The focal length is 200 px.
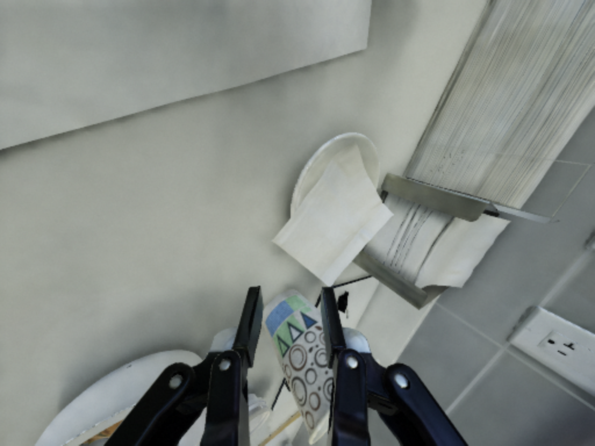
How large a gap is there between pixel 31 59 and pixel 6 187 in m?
0.055

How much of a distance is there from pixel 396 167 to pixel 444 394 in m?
0.418

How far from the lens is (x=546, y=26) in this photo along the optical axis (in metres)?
0.202

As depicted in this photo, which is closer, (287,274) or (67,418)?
(67,418)

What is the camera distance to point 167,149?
114mm

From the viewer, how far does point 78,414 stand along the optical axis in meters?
0.121

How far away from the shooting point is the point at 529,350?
11.11 inches

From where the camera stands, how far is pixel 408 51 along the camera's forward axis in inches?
7.62

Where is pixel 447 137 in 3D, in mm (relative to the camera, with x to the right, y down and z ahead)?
(199, -113, 260)

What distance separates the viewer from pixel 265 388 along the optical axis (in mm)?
336

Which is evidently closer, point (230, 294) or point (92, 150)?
point (92, 150)

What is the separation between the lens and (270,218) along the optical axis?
7.14 inches

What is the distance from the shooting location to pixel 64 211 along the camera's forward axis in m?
0.100

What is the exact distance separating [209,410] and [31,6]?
6.26 inches

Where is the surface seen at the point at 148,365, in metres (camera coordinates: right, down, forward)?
(-0.114, 0.108, 0.149)

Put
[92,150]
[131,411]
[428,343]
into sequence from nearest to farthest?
[131,411] < [92,150] < [428,343]

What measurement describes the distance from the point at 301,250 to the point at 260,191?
0.230 feet
